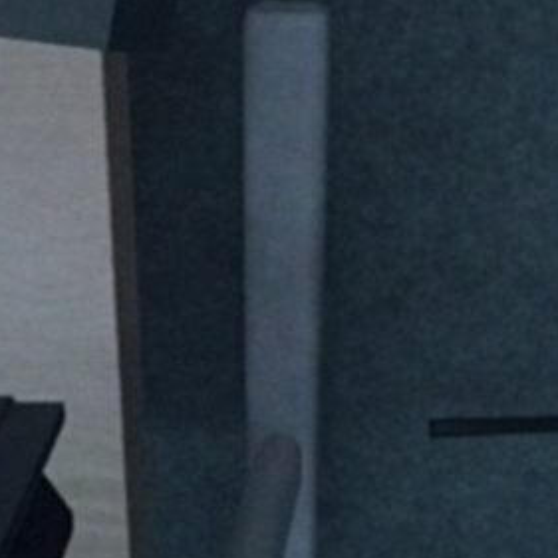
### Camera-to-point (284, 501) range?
0.905 m

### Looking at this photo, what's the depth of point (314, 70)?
0.894 m

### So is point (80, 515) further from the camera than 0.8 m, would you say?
Nope

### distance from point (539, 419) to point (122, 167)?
0.552 m

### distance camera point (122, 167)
0.363 m

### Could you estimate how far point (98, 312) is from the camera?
0.366 m

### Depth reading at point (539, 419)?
0.851 m

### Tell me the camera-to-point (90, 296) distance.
0.364 m

